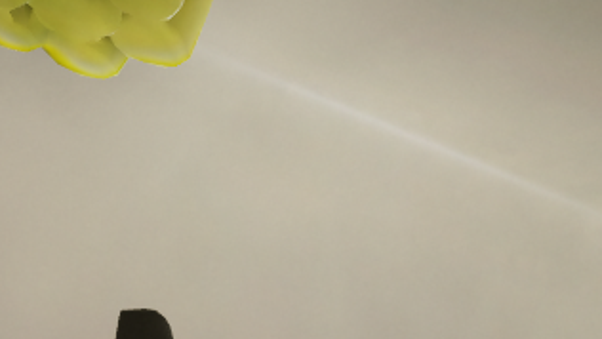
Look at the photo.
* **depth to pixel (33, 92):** 8 inches
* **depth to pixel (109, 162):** 9 inches
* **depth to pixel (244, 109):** 9 inches
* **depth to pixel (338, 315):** 9 inches
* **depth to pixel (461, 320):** 10 inches
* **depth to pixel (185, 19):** 6 inches
